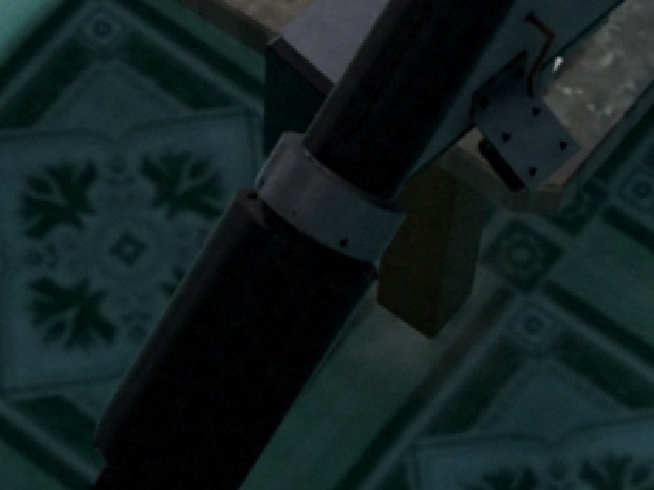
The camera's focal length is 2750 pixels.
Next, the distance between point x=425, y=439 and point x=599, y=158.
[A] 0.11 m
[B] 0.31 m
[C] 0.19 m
B
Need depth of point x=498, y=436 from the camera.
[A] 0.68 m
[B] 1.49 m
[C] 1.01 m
B
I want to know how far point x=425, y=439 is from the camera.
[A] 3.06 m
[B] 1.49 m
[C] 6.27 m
B
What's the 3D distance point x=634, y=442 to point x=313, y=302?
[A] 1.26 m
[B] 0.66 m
B
